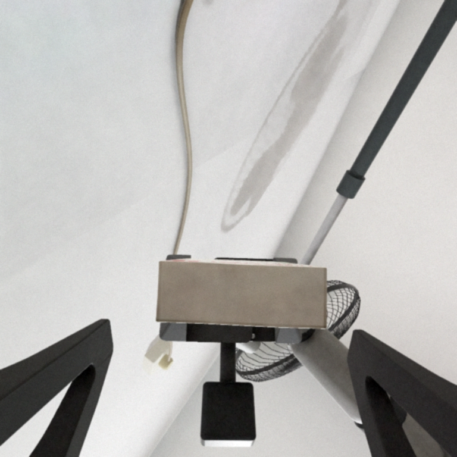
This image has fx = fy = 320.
how much to nudge the hand left or right for the small white box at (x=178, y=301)
=> My estimate is 20 millimeters to the left.
Is the separation between the point at (x=22, y=71) and the tool tip below 400 millimeters? (yes/no)
=> Yes
Break down the path from the hand to the point at (x=142, y=8) into its three gripper-frame parts.
=> 80 millimeters to the left, 147 millimeters up and 238 millimeters forward.
How far is the small white box in front of your fingers, counting only the gripper's forward direction?
=> Approx. 13 millimeters.
After a 68 millimeters push forward along its pointing axis, is the end effector still shy of the point at (x=234, y=401)? (yes/no)
=> Yes
wrist view, how much up or down to line the jaws with the small white box?
=> The small white box is 6 millimeters up.
Is the point at (x=234, y=401) left or right of the gripper, and by how much?
=> 2 millimeters to the right.
